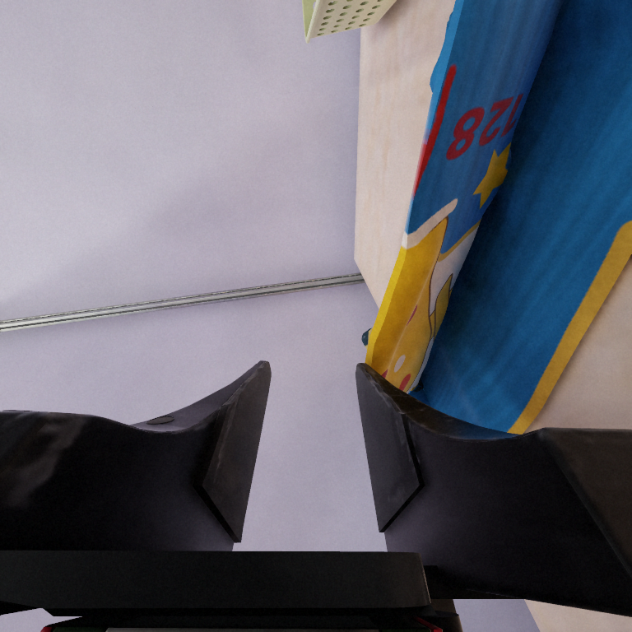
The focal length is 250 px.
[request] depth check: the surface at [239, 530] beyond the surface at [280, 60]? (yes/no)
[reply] no
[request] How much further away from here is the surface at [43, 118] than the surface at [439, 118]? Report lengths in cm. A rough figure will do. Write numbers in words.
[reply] thirty centimetres
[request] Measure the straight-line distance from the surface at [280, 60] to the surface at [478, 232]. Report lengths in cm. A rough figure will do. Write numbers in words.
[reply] forty-one centimetres
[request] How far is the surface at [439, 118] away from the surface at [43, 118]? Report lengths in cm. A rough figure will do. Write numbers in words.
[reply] fifty-nine centimetres
